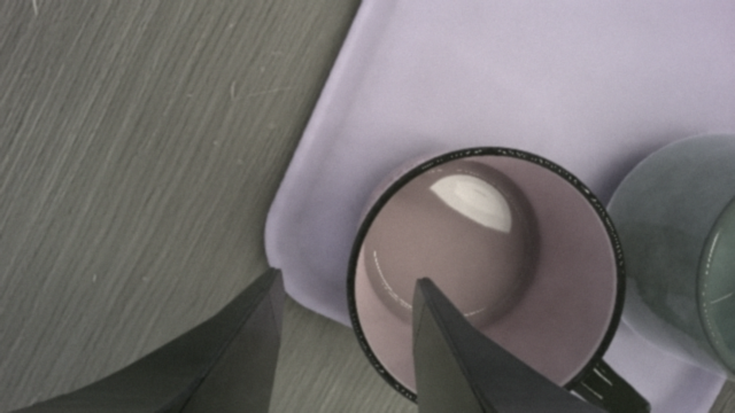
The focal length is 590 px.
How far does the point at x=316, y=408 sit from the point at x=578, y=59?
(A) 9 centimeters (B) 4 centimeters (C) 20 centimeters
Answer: C
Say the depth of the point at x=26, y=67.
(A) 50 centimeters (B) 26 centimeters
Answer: B
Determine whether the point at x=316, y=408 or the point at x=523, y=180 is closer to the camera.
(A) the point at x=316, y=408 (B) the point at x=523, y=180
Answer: B
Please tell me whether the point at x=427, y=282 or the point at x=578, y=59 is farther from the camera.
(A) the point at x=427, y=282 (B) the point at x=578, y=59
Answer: B
